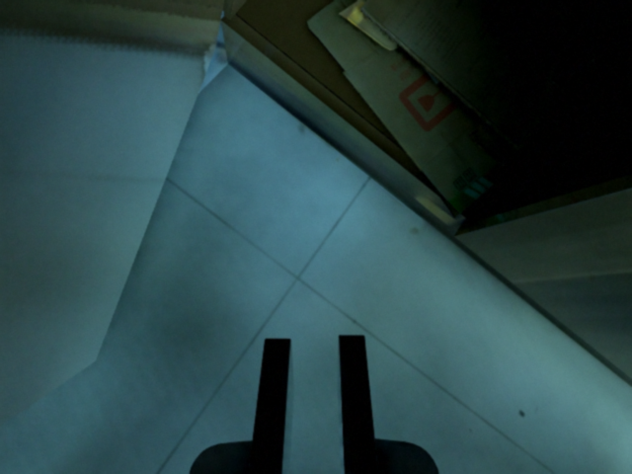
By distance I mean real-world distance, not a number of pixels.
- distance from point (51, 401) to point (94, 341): 17 cm
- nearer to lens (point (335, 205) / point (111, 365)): point (111, 365)
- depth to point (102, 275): 39 cm
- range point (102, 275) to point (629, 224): 45 cm
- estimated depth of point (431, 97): 67 cm
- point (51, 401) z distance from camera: 59 cm
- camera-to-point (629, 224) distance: 46 cm
